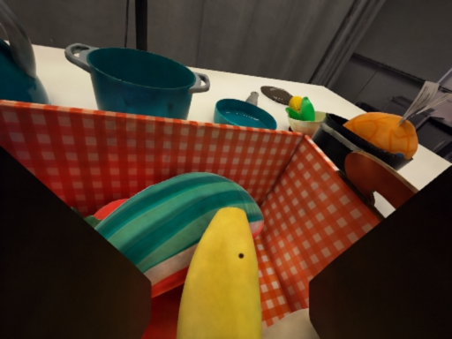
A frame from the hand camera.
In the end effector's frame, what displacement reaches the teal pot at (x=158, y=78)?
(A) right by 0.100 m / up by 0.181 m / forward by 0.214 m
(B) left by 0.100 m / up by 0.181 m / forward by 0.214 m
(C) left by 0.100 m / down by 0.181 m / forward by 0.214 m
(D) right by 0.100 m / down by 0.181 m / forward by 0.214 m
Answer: (B) left by 0.100 m / up by 0.181 m / forward by 0.214 m
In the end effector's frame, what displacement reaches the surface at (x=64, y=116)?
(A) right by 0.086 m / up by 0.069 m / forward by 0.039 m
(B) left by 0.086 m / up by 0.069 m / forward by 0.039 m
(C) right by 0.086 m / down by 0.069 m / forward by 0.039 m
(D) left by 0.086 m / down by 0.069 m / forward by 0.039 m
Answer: (B) left by 0.086 m / up by 0.069 m / forward by 0.039 m
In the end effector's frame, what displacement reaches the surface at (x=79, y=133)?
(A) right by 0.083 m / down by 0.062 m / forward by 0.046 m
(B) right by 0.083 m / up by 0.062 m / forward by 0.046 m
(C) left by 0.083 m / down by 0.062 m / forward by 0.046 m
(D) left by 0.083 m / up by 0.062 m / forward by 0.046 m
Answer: (D) left by 0.083 m / up by 0.062 m / forward by 0.046 m
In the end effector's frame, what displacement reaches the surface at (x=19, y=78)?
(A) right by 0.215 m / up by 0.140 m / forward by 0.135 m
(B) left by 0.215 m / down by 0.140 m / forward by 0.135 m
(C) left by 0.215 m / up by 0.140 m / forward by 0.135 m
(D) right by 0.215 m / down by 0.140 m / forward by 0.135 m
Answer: (C) left by 0.215 m / up by 0.140 m / forward by 0.135 m
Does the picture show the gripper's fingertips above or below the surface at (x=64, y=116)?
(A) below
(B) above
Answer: (A) below
